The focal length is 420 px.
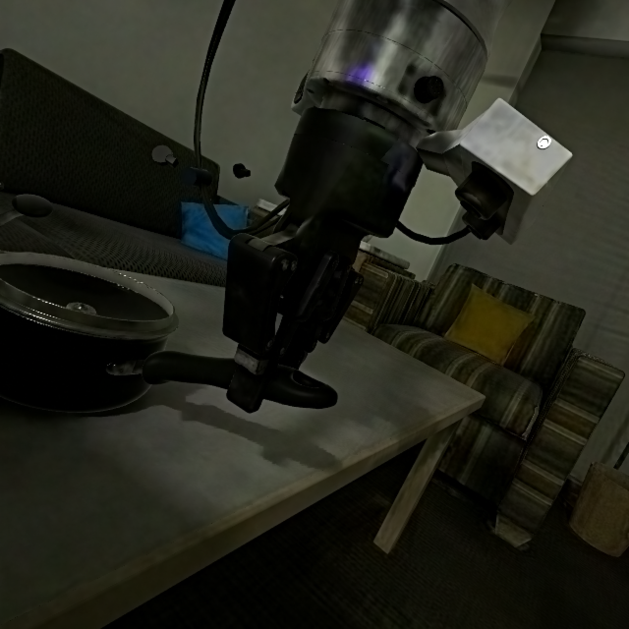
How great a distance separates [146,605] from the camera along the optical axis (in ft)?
2.168

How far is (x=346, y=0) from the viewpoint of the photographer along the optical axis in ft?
0.681

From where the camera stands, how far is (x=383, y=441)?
0.492 metres

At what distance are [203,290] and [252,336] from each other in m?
0.673

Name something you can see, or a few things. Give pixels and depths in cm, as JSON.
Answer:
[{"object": "cookware", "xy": [43, 294], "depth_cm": 34.5}, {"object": "yellow cushion", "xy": [503, 321], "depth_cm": 163.4}]

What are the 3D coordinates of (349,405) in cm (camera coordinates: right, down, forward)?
(4.7, 12.2, 56.1)

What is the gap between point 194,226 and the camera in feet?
4.809

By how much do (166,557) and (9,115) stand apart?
122.8cm

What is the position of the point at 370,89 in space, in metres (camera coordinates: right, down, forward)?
(0.026, -0.106, 0.198)

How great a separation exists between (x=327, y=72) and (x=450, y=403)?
689 mm

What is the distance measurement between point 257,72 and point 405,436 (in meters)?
1.834

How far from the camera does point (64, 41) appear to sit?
126.2cm

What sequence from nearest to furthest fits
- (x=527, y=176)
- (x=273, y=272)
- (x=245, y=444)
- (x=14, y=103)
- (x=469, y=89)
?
(x=527, y=176) → (x=273, y=272) → (x=469, y=89) → (x=245, y=444) → (x=14, y=103)

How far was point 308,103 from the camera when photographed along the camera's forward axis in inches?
10.42

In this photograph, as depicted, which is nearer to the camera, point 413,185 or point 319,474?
point 413,185

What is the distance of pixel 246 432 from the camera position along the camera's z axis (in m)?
0.386

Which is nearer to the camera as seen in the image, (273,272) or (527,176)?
(527,176)

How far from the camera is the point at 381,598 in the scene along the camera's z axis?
0.870m
